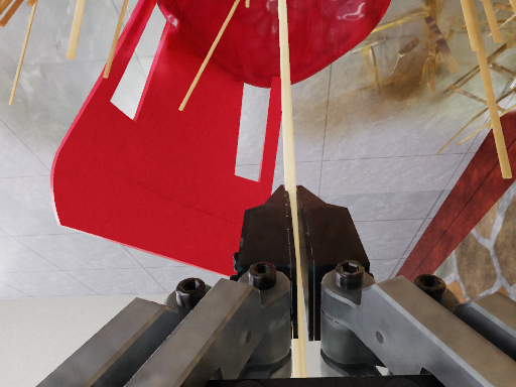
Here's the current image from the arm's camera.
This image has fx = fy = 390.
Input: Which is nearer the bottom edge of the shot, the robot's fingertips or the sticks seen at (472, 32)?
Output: The robot's fingertips
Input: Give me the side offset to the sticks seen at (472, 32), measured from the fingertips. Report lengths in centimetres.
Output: Right: 7.0 cm
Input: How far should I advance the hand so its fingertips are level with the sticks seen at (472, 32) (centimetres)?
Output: Approximately 3.7 cm
